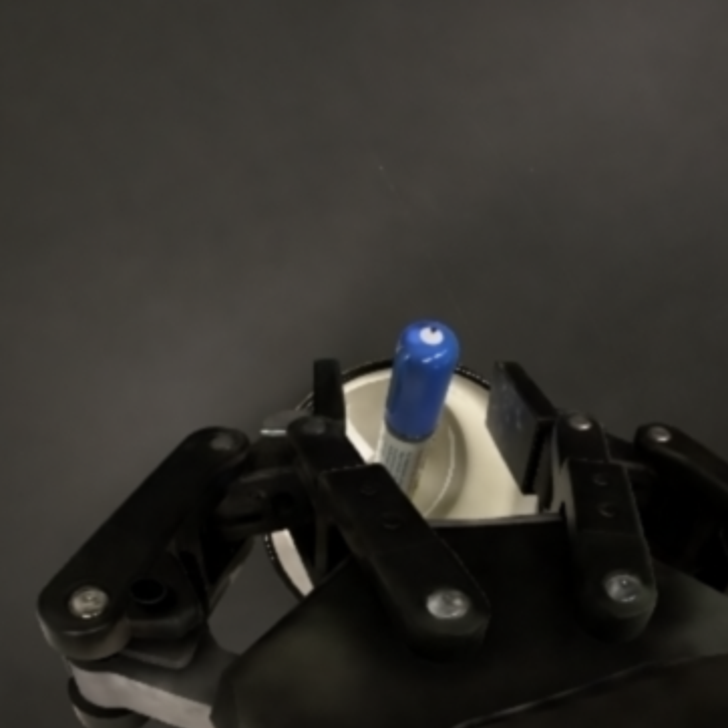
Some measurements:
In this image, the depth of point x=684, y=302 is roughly 0.291 m.
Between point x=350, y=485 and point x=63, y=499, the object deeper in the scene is point x=63, y=499.
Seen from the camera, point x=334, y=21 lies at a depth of 0.268 m.
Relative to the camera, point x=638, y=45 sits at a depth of 0.285 m.
